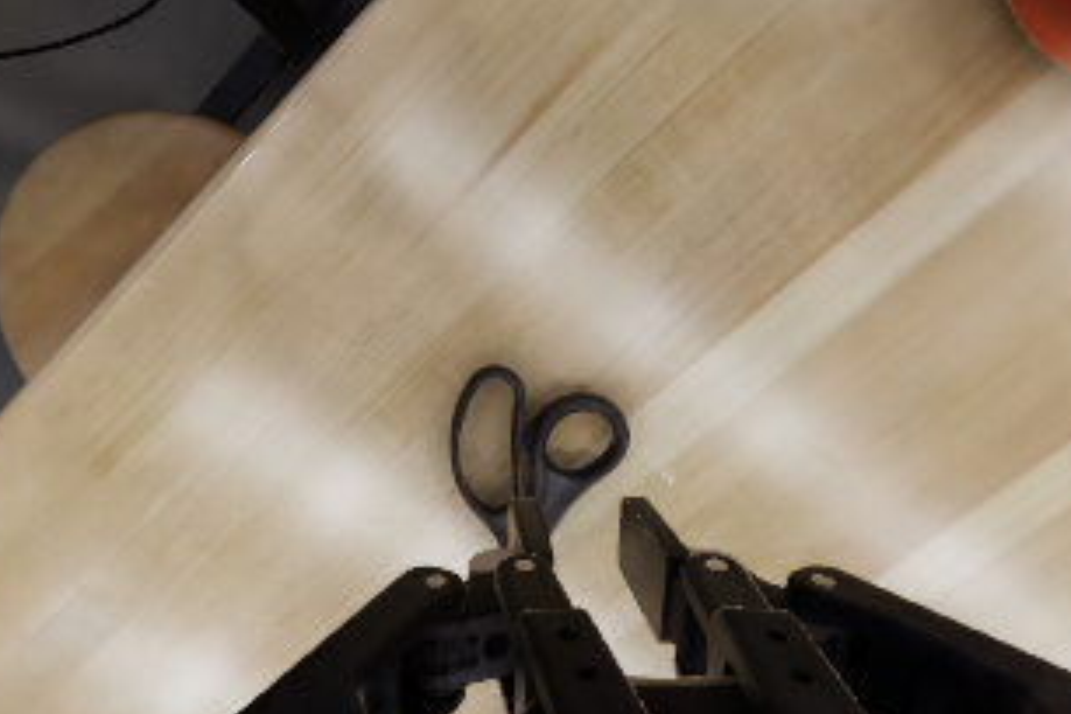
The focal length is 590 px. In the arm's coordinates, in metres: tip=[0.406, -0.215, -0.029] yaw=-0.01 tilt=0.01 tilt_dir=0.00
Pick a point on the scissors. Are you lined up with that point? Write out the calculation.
Scissors: at (568, 488)
Spot straight below the gripper: (542, 449)
Error right in the picture ≈ 0.011 m
Error up in the picture ≈ -0.017 m
Picture right, in the arm's axes = (cos(yaw), sin(yaw)) = (cos(-0.01), sin(-0.01)) = (1.000, -0.010)
Picture up, in the arm's axes = (-sin(yaw), cos(yaw)) = (0.010, 1.000)
Move = error right · picture right + error up · picture up = 0.011 · (1.000, -0.010) + (-0.017) · (0.010, 1.000) = (0.011, -0.017) m
New position = tip + move = (0.406, -0.215) + (0.011, -0.017) = (0.417, -0.232) m
Distance to move = √(0.011² + (-0.017)²) = 0.02025 m
Lined up (within 0.02 m)? 0.02025 ≥ 0.02, so no
